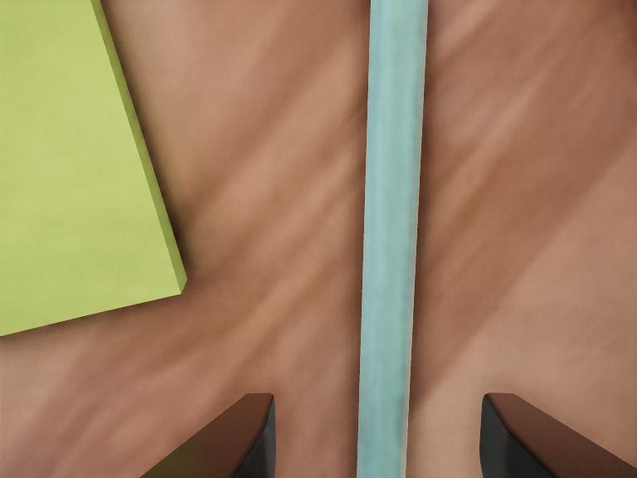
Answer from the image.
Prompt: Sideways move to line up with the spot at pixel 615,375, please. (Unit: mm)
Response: I'd say 37 mm right.

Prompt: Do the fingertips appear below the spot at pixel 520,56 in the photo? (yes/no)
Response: Yes.

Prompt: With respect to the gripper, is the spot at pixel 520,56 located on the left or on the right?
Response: Right, that's it.

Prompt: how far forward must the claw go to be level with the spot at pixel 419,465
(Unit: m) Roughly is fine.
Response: Approximately 0.01 m.

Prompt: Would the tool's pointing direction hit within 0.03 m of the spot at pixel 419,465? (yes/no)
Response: yes

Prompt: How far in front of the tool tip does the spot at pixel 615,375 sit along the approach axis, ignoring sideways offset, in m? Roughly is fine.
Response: Estimated 0.01 m.

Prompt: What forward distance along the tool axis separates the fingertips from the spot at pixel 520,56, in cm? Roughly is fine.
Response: 1 cm ahead.

